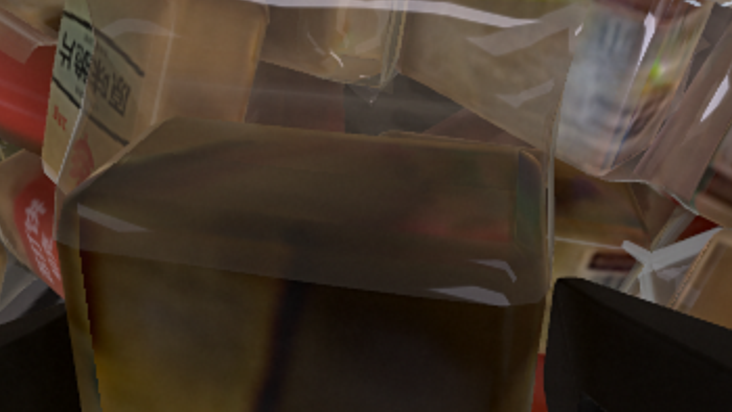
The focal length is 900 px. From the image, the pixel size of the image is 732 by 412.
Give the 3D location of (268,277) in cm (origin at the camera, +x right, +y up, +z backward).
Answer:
(-0.8, -0.6, -7.5)

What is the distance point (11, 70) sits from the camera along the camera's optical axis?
26.4 cm

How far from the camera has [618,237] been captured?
222 millimetres

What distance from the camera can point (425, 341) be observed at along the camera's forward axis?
0.245 feet

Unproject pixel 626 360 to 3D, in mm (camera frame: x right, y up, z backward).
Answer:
(22, -13, -74)

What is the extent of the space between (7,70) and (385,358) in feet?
0.732

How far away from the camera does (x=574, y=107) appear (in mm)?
204

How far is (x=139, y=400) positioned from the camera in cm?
8.2

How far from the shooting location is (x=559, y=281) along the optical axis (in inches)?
3.79

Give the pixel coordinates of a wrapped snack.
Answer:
[272, 231]

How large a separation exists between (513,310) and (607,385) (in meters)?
0.013

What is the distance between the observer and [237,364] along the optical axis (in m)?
0.079

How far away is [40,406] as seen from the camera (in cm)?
8.2

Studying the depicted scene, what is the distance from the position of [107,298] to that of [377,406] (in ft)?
0.084
